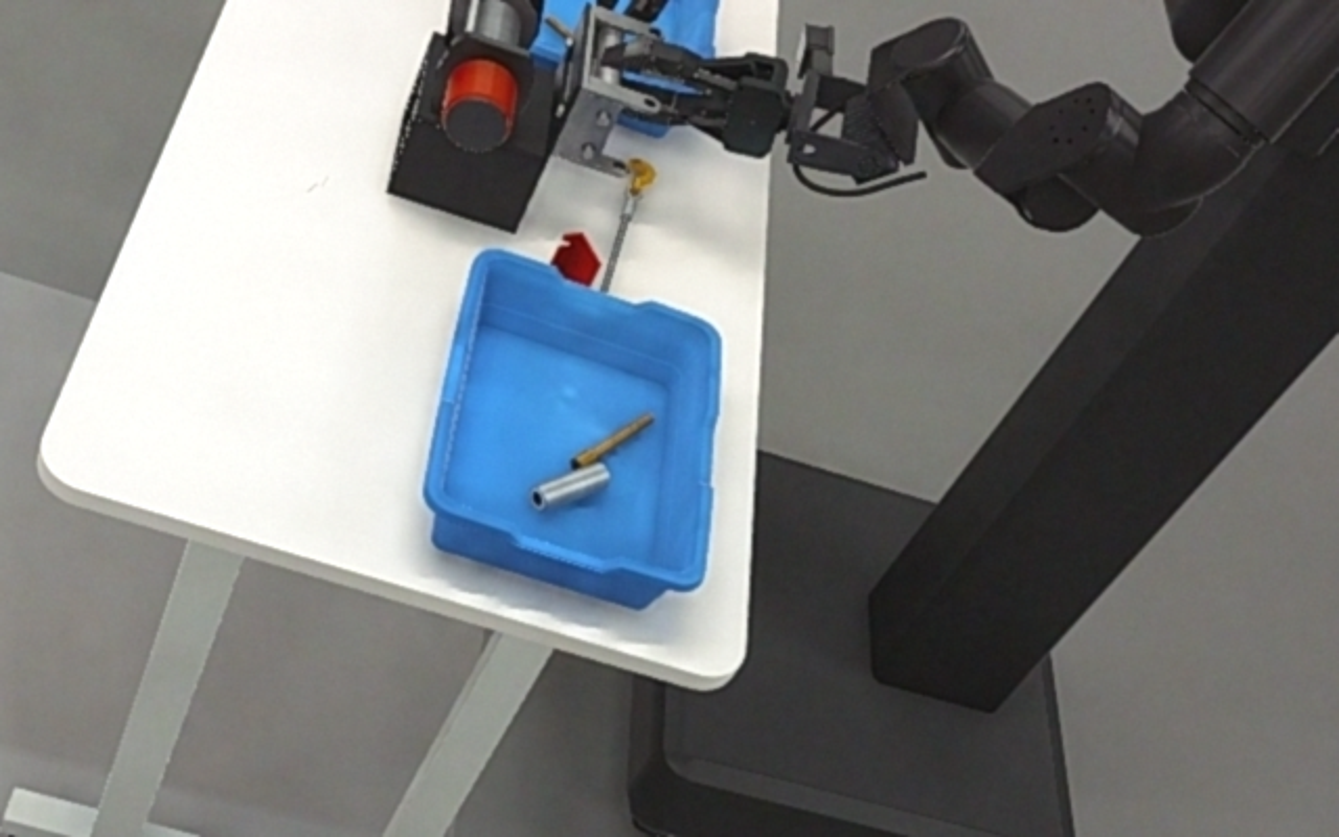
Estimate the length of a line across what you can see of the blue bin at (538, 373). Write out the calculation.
Physical size ≈ 24.1 cm
Edge pixels: (439, 397), (711, 465)
Apparent size = √((711 - 439)² + (465 - 397)²) = 280 px
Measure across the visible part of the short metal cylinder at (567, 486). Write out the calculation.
Physical size ≈ 7.5 cm
Edge pixels: (529, 501), (608, 472)
Apparent size = √((608 - 529)² + (501 - 472)²) = 84 px
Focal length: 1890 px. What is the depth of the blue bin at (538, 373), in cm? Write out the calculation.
Distance from the camera = focal length × physical size / apparent size = 1890 × 24.1 / 280 = 162.7 cm
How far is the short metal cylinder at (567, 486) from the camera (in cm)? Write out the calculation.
Distance from the camera = focal length × physical size / apparent size = 1890 × 7.5 / 84 = 168.8 cm
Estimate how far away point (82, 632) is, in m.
2.233
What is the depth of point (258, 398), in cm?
157.3
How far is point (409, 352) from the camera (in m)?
1.674
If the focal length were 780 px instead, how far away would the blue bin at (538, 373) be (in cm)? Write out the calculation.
Distance from the camera = focal length × physical size / apparent size = 780 × 24.1 / 280 = 67.1 cm
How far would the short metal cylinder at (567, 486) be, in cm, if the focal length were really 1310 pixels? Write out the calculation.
Distance from the camera = focal length × physical size / apparent size = 1310 × 7.5 / 84 = 117.0 cm
